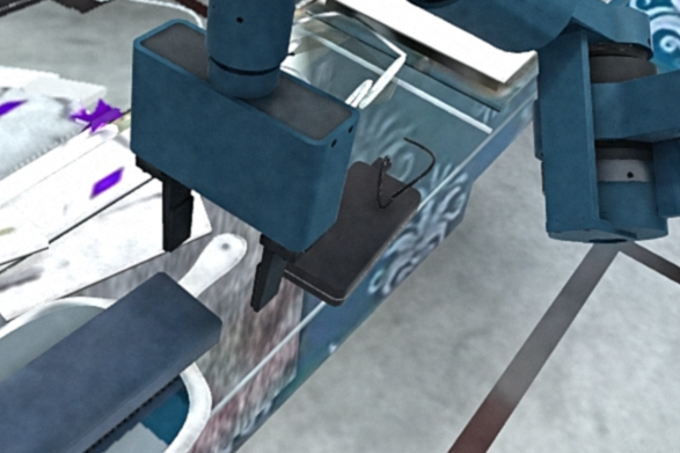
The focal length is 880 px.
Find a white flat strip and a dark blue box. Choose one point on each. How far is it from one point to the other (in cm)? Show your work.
White flat strip: pixel (57, 158), depth ≈ 70.7 cm
Dark blue box: pixel (172, 330), depth ≈ 58.8 cm
Offset in the image plane ≈ 15.2 cm
Depth offset = 70.7 − 58.8 = 11.9 cm
Straight-line distance = √(offset in the image plane² + depth offset²) = √(15.2² + 11.9²) = 19.3 cm
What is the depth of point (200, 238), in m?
0.69
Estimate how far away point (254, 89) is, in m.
0.50
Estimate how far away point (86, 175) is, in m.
0.70
